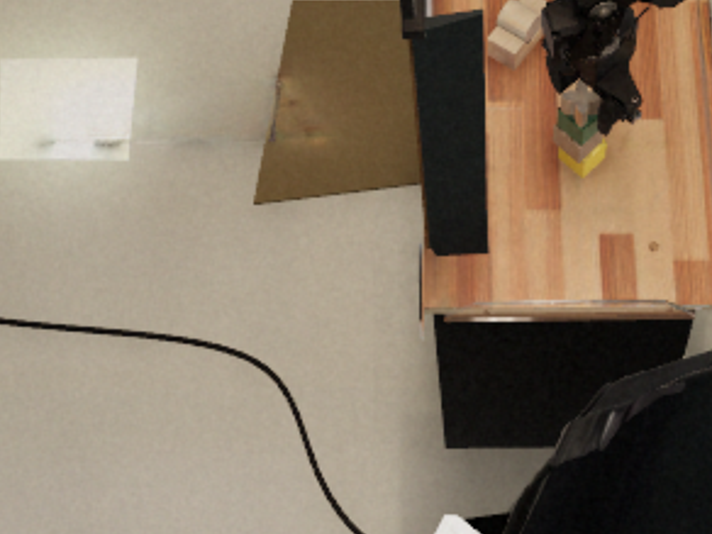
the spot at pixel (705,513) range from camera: 1.28 metres
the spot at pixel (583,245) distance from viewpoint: 1.46 metres
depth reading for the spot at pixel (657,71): 1.52 metres
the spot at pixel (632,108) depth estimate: 1.33 metres
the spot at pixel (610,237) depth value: 1.47 metres
